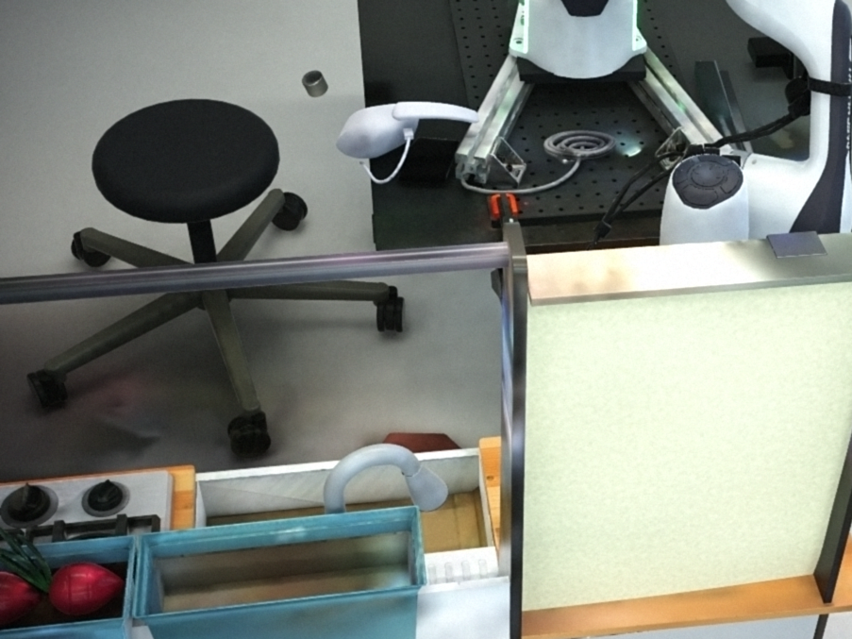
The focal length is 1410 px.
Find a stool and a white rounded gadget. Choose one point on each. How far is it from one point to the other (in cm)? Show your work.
Stool: pixel (205, 155), depth ≈ 229.5 cm
White rounded gadget: pixel (359, 140), depth ≈ 178.0 cm
Difference across the image ≈ 34.4 cm
Depth difference = 229.5 − 178.0 = 51.5 cm
Straight-line distance = √(difference across the image² + depth difference²) = √(34.4² + 51.5²) = 61.9 cm
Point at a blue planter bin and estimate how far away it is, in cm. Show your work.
Location: (335, 583)
Opposite edges: (132, 609), (426, 579)
Apparent size = √((426 − 132)² + (609 − 579)²) = 296 px
True size ≈ 26.4 cm
Distance = focal length × true size / apparent size = 1410 × 26.4 / 296 = 125.8 cm
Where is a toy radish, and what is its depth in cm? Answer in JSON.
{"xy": [85, 580], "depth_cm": 129.0}
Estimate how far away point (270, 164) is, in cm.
230.8
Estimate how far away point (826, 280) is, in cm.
118.3
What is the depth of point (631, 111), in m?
1.91
